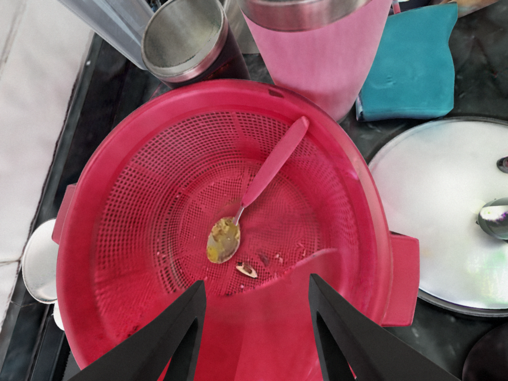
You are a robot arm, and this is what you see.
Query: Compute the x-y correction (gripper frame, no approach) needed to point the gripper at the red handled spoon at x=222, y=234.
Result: left: 1.5 inches, then down: 2.5 inches
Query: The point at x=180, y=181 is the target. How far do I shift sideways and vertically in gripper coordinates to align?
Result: left: 3.7 inches, then down: 0.6 inches
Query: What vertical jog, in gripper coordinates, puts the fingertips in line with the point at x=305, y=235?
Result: down: 2.0 inches
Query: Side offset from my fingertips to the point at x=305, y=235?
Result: right: 1.9 inches
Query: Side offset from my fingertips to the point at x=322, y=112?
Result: right: 1.8 inches
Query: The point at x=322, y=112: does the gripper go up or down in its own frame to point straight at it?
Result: up
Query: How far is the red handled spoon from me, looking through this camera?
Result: ~10.3 inches
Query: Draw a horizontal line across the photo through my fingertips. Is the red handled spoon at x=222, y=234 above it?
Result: yes
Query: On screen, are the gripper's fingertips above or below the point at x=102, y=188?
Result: below
